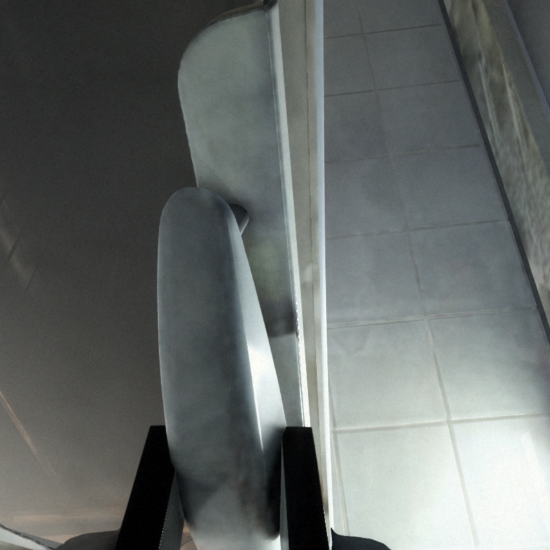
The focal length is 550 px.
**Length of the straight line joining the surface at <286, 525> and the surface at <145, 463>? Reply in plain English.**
Measured point to point, the surface at <286, 525> and the surface at <145, 463> are 3.0 centimetres apart.

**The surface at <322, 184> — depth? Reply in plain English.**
Relative to the camera, the surface at <322, 184> sits at a depth of 15.2 centimetres.

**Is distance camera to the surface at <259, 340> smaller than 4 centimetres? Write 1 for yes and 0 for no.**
0

